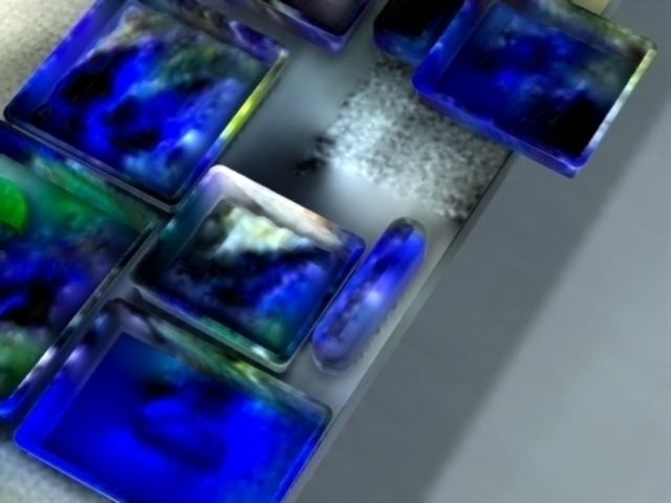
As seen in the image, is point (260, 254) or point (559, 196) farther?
point (559, 196)

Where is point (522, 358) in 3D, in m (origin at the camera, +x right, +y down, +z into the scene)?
(0.193, 0.111, 1.741)

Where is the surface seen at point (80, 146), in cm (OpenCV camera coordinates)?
(-14.5, -6.0, 95.9)

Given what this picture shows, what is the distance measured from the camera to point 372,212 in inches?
37.42

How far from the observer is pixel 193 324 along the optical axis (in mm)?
906

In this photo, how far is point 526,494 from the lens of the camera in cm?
166.6

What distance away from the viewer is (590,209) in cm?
183.4

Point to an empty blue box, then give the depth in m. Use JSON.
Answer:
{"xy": [250, 441], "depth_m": 0.876}

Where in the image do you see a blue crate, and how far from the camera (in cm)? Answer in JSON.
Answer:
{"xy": [87, 182], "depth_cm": 93.6}

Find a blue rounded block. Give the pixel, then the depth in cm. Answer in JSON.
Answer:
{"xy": [406, 235], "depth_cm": 90.4}

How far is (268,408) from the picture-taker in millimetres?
886

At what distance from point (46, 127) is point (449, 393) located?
2.738ft

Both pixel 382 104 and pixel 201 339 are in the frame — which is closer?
pixel 201 339

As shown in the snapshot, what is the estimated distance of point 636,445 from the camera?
5.557ft

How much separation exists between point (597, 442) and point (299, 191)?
82.3 cm

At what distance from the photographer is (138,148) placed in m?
0.951

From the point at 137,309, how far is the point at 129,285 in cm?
3.6

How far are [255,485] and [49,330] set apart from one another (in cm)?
14.0

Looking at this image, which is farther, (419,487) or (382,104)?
(419,487)

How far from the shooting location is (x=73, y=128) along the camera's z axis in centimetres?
95.9
